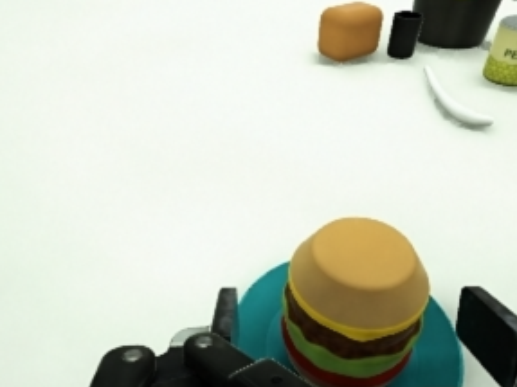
Who's farther from the camera here, the white curved rod or the toy loaf? Answer: The toy loaf.
Determine the physical width of the toy loaf. No need to be exact. Answer: 6 centimetres.
Pick the nearer of the black beaker and the toy burger. Answer: The toy burger.
